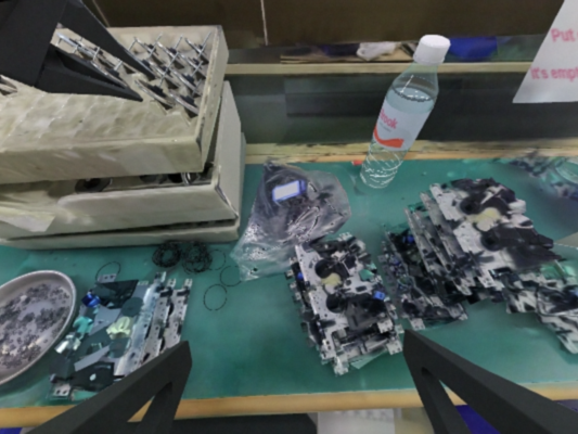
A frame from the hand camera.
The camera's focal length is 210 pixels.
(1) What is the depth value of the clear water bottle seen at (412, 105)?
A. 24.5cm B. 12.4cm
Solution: A
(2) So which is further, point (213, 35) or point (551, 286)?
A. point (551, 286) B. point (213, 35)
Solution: B
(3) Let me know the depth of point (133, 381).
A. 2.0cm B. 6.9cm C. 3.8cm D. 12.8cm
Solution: B
